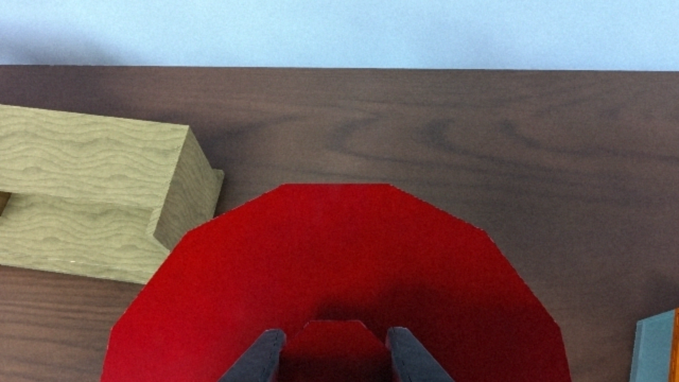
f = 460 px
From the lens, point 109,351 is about 110 mm away.
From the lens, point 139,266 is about 358 mm away.
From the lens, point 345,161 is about 455 mm away.
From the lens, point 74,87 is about 497 mm away.
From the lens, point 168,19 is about 466 mm away.
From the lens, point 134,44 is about 498 mm away.
